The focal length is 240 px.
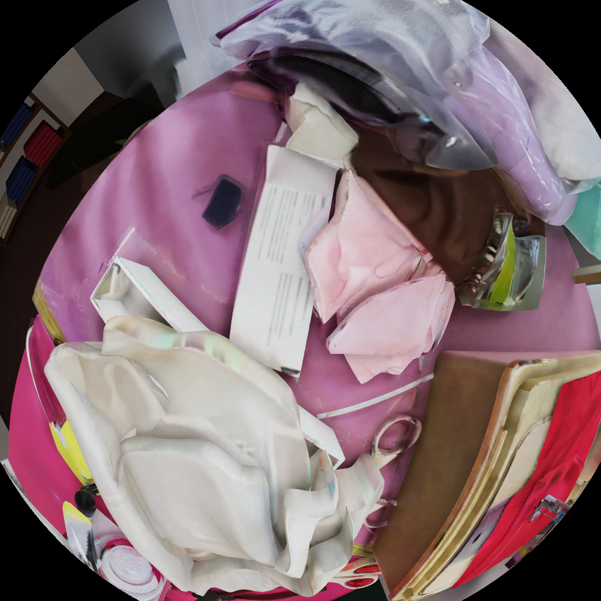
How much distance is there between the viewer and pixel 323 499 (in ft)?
0.227

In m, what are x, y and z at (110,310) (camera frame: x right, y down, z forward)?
(-0.117, 0.006, 0.112)

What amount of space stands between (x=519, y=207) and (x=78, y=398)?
12.19 inches

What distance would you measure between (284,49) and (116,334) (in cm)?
19.4

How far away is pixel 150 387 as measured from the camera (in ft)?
0.322

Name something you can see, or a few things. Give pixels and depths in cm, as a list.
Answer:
- clear plastic bag (413, 72): 6.1 cm
- pink cloth scrap (351, 250): 11.4 cm
- white printed flat box (280, 278): 12.8 cm
- purple stuffed bag (540, 199): 8.5 cm

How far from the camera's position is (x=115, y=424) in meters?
0.089

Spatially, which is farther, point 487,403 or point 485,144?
point 487,403

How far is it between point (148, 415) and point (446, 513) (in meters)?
0.191

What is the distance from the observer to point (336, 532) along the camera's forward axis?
0.082 metres

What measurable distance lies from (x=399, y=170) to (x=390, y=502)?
244 millimetres

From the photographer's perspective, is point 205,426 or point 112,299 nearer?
point 205,426

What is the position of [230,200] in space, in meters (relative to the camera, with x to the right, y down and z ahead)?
(-0.048, -0.069, 0.147)

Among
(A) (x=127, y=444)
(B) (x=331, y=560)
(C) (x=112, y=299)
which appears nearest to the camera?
(B) (x=331, y=560)

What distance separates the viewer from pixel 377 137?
109 millimetres

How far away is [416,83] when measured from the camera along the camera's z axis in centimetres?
6.5

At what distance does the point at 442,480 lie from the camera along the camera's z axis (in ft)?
0.336

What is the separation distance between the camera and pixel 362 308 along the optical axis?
0.124m
